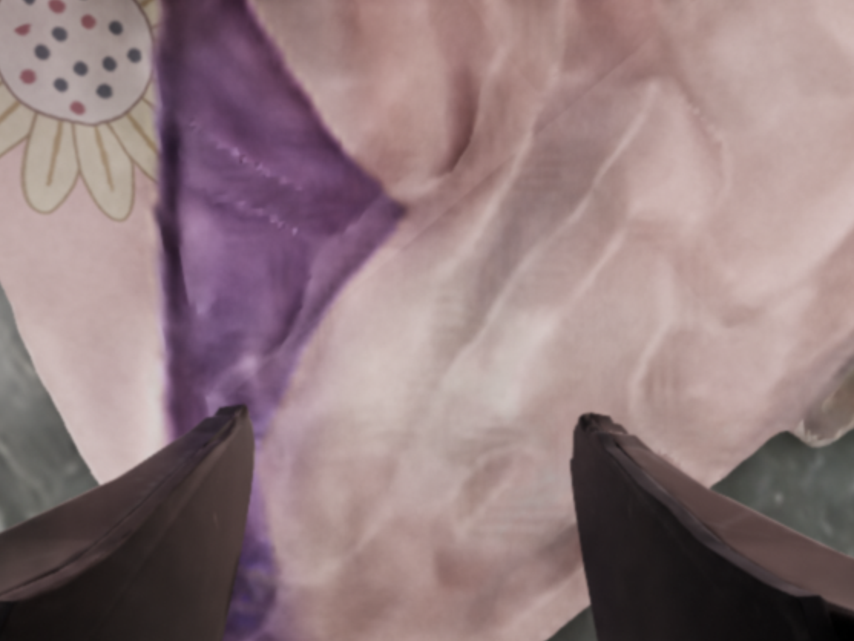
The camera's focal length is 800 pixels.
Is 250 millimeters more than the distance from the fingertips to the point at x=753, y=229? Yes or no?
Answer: yes
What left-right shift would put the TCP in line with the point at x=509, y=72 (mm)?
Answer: right: 22
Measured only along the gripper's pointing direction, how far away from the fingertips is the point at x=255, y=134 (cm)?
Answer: 6.6
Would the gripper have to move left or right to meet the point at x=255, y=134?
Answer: left
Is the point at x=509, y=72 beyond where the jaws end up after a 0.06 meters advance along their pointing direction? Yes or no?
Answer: yes
